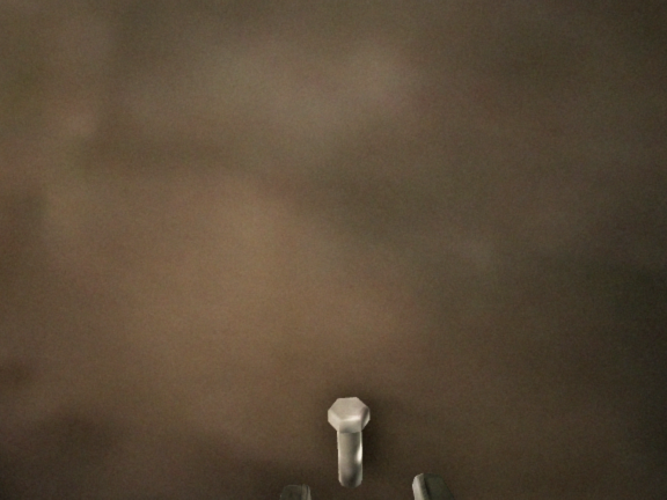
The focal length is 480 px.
I'd like the distance from the camera to pixel column 346, row 421.
A. 10.1 cm
B. 21.0 cm
A.
The bolt at pixel column 345, row 414 — depth?
A. 17.6 cm
B. 10.2 cm
B.
Tell me the distance from the camera to pixel column 434, row 495.
A. 2.7 cm
B. 8.6 cm
C. 1.5 cm
D. 4.8 cm
B.
